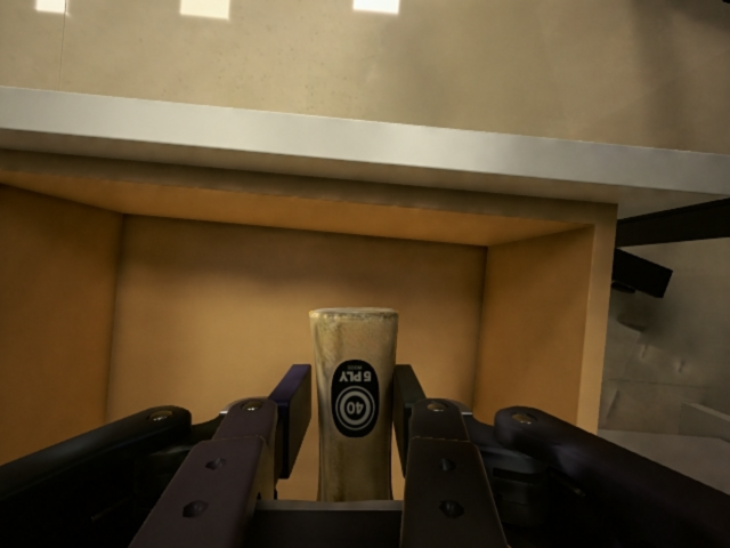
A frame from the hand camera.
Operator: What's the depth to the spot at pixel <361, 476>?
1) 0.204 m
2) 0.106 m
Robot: 2)
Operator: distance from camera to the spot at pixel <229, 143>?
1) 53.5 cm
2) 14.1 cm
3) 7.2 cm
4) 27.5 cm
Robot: 2)
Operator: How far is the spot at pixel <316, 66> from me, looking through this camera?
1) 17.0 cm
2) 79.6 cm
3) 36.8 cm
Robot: 2)
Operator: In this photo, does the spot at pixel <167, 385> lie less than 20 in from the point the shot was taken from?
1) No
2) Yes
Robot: 2)
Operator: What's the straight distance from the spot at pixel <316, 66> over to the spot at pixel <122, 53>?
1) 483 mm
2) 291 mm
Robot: 1)
